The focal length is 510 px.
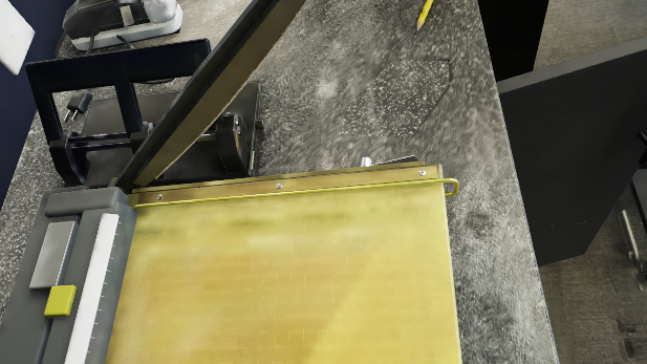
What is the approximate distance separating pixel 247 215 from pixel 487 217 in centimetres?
23.6

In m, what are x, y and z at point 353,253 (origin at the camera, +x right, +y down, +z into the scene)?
(0.027, 0.064, 0.461)

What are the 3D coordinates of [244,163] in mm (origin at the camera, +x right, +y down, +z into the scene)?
(-88, -21, 569)

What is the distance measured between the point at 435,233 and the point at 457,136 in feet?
0.497

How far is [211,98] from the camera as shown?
16.18 inches

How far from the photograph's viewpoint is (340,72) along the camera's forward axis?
64.4 centimetres

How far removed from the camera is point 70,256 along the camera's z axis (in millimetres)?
498

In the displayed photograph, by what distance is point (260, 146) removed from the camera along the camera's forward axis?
1.998 feet

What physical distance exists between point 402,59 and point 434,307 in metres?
0.332

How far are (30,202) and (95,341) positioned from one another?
269 mm

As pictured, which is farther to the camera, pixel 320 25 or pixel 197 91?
pixel 320 25

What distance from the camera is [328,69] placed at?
651 mm

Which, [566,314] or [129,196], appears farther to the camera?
[566,314]

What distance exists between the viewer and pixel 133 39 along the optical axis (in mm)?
740

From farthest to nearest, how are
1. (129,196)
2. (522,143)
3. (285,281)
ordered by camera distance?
1. (522,143)
2. (129,196)
3. (285,281)

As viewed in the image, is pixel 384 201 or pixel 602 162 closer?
pixel 384 201

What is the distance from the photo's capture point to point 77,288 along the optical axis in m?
0.472

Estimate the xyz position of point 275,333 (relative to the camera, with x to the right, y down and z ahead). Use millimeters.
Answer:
(-41, 129, 437)

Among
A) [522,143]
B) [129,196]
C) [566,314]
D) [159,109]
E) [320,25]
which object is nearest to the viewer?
[129,196]

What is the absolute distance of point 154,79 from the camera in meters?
0.542

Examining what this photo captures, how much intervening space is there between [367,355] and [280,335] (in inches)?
2.99

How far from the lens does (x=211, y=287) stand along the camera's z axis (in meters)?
0.471

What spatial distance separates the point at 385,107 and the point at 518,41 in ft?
3.065
